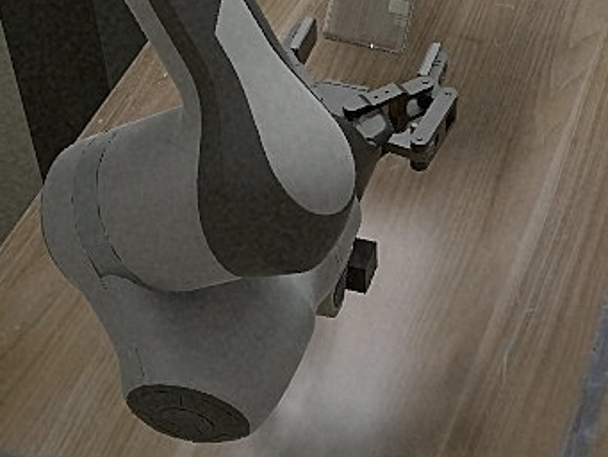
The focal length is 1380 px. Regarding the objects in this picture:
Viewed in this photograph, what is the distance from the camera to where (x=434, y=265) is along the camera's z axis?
1090 mm

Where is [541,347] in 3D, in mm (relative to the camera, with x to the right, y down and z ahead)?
(179, 90, 1033)

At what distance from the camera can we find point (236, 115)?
66.4cm

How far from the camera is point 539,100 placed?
47.59 inches

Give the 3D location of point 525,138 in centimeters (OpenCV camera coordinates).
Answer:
(19.1, -7.8, 117.9)

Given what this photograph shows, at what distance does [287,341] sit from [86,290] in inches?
4.46

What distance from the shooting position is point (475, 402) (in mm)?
1003

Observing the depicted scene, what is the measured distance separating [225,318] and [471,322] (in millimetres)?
346

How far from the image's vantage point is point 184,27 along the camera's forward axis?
0.661 meters

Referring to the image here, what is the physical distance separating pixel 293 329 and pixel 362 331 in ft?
0.923

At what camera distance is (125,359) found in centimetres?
74.8

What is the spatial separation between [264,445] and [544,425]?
0.661 feet

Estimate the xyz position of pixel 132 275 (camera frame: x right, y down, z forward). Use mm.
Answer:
(-89, 25, 728)

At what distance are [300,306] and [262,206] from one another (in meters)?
0.131

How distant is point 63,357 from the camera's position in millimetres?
1044

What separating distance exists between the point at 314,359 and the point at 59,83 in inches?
35.10

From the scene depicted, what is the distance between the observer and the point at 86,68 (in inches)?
69.81

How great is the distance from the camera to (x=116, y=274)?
28.80 inches
